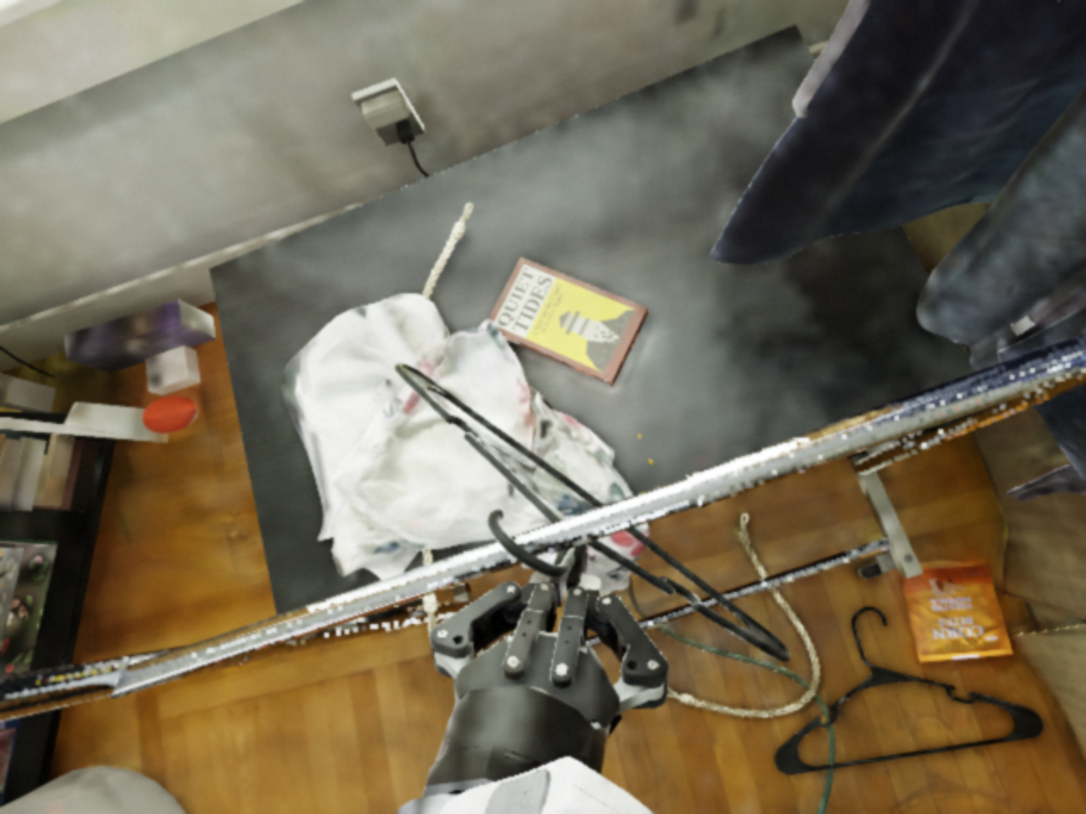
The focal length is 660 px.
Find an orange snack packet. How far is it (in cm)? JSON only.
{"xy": [944, 596], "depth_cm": 108.8}
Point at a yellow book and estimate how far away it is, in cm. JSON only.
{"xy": [572, 319], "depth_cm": 84.3}
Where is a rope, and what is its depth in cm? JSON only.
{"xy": [711, 706], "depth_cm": 113.5}
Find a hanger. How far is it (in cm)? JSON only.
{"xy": [788, 758], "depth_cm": 110.3}
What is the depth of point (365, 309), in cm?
88.0
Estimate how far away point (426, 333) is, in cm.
86.1
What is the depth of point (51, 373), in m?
1.575
